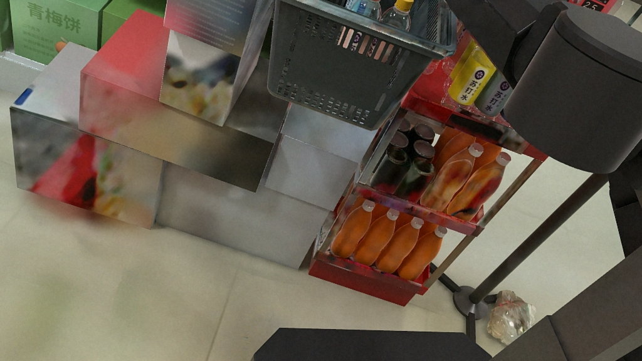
Prompt: How far does the red display stand located at <378, 288> lie from the point of view of this shot?
Response: 1.61 m

Prompt: Distance of the shopping basket located at <340, 73> from the lens?
Response: 0.95 m

Prompt: what depth is the light grey rectangular panel located at <333, 172> at
Response: 1.31 m

